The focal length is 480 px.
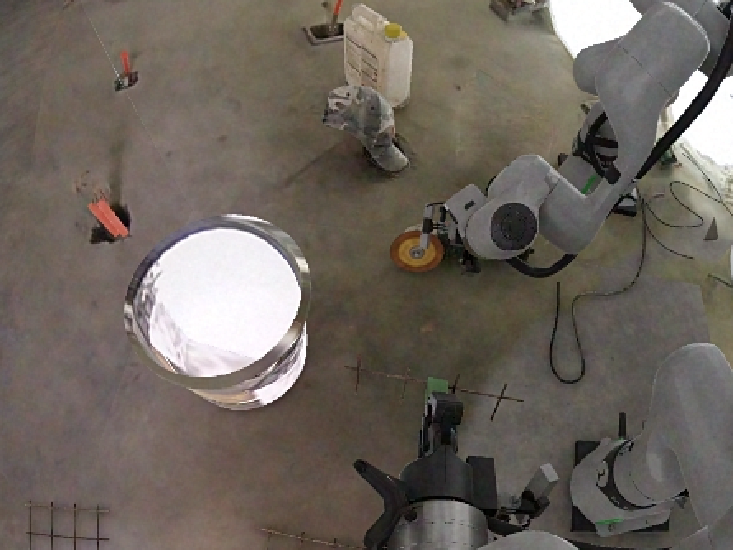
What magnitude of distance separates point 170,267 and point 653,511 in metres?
0.948

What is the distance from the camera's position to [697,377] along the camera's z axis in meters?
0.456

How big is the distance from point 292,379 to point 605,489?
57.4cm

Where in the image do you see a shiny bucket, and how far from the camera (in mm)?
(196, 320), 933 mm

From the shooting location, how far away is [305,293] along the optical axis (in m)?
0.719

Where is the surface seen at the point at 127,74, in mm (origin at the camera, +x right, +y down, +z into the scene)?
(-866, -732, 1479)

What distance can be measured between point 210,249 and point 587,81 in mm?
816

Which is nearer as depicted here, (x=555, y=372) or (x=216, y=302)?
(x=555, y=372)

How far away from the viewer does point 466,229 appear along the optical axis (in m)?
0.767

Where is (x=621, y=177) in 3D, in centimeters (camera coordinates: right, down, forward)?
(37.2, -14.7, 61.9)

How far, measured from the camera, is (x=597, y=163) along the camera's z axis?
0.996m

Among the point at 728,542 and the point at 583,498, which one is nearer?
the point at 728,542

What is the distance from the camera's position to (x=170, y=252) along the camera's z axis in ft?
2.610

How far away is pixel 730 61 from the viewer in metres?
0.467

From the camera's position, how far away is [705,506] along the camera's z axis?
1.325ft

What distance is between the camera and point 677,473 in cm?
51.1

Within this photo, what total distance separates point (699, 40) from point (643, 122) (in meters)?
0.148

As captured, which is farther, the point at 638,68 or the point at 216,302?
the point at 216,302
